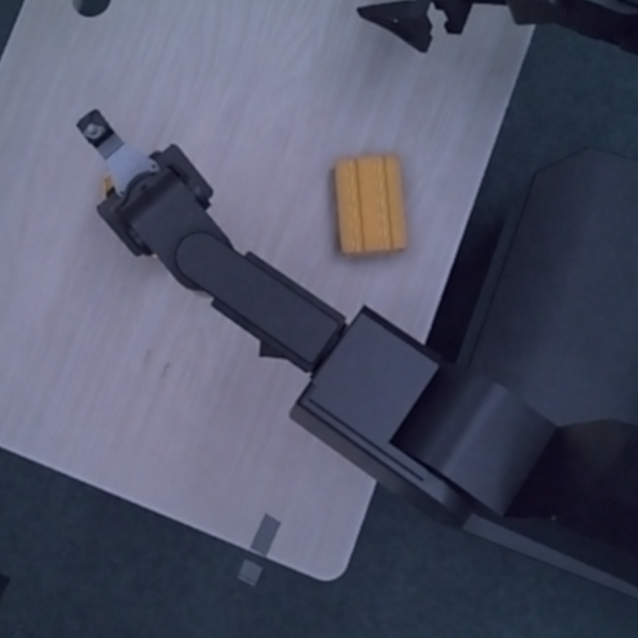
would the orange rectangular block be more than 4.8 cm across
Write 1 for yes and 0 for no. 1
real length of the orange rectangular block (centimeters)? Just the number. 10.9
